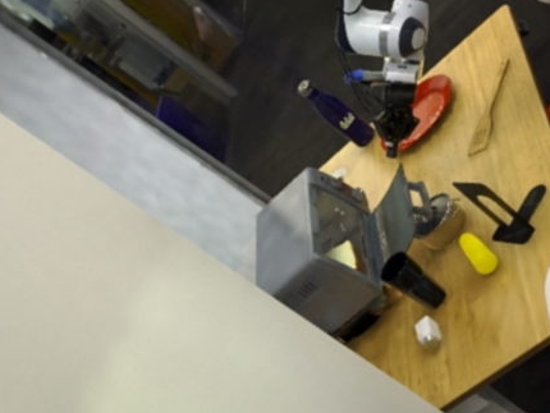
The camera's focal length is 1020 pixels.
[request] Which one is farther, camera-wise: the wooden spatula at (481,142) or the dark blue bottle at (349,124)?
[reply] dark blue bottle
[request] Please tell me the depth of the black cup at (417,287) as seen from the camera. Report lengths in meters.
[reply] 2.13
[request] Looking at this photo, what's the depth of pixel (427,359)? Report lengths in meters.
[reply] 2.08
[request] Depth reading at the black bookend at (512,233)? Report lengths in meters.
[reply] 2.11
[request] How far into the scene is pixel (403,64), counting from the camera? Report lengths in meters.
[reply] 2.25
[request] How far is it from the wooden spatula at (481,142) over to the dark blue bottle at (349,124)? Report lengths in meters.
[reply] 0.54
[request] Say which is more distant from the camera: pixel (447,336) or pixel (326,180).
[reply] pixel (326,180)
